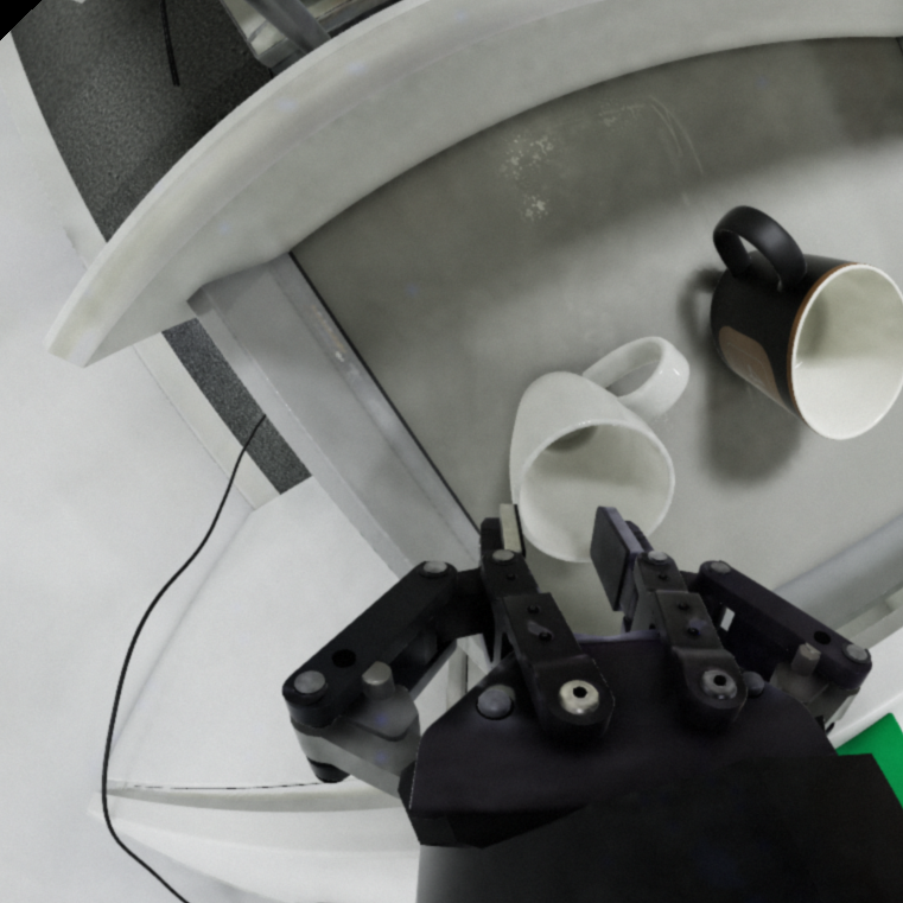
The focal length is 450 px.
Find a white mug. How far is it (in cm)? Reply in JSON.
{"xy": [555, 464], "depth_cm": 26.1}
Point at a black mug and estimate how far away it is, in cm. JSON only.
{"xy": [843, 347], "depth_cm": 20.1}
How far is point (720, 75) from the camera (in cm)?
15.2
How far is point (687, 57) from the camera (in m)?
0.149
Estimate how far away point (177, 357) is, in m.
0.911
